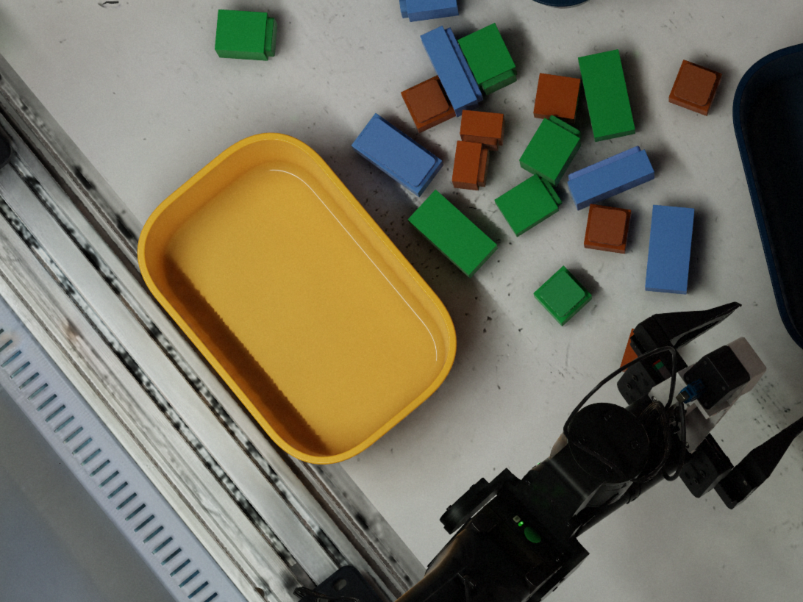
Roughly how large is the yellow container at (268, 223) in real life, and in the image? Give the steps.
Actual size: about 24.5 cm
Edges: (195, 174), (399, 422)
Size in pixels = sqrt((399 - 195)^2 + (422 - 174)^2) = 321 px
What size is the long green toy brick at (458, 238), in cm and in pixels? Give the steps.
Actual size: about 6.6 cm
Edges: (421, 205), (484, 262)
Size in pixels = sqrt((484 - 421)^2 + (262 - 205)^2) = 85 px
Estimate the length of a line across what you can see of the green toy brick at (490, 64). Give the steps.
Actual size: about 5.0 cm
Edges: (475, 31), (502, 88)
Size in pixels = sqrt((502 - 475)^2 + (88 - 31)^2) = 63 px
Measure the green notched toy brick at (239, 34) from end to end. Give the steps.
Actual size: about 4.8 cm
Edges: (216, 33), (276, 37)
Size in pixels = sqrt((276 - 216)^2 + (37 - 33)^2) = 60 px
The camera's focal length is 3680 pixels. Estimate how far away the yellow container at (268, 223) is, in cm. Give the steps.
Depth = focal length * actual size / size in pixels = 3680 * 24.5 / 321 = 280.9 cm
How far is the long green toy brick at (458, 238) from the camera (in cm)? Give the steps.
Depth = focal length * actual size / size in pixels = 3680 * 6.6 / 85 = 285.7 cm
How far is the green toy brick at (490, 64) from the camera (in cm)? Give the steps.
Depth = focal length * actual size / size in pixels = 3680 * 5.0 / 63 = 292.1 cm
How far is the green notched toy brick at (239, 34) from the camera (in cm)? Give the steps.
Depth = focal length * actual size / size in pixels = 3680 * 4.8 / 60 = 294.4 cm
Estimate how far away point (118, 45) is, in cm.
286.6
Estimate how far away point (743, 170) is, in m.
2.823
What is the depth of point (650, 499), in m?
2.797
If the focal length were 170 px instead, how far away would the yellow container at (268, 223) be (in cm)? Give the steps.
Depth = focal length * actual size / size in pixels = 170 * 24.5 / 321 = 13.0 cm
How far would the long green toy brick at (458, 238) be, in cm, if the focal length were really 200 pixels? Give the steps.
Depth = focal length * actual size / size in pixels = 200 * 6.6 / 85 = 15.5 cm
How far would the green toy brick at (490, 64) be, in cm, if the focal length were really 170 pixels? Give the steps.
Depth = focal length * actual size / size in pixels = 170 * 5.0 / 63 = 13.5 cm
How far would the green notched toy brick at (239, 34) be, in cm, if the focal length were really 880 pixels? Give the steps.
Depth = focal length * actual size / size in pixels = 880 * 4.8 / 60 = 70.4 cm
